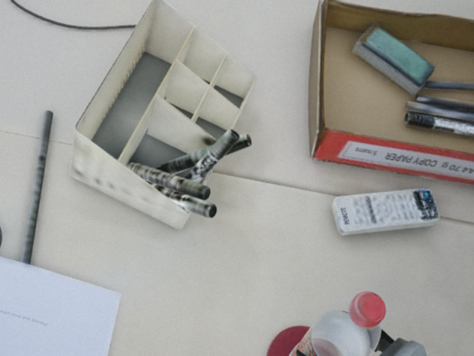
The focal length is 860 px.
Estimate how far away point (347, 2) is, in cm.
119.8
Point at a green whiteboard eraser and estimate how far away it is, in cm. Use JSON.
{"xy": [391, 52], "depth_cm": 120.2}
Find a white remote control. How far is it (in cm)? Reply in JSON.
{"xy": [369, 214], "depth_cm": 108.9}
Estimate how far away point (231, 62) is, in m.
1.116
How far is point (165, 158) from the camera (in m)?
1.101
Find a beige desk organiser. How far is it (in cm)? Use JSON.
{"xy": [171, 100], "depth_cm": 113.5}
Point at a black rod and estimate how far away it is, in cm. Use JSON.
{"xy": [47, 125], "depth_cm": 108.3}
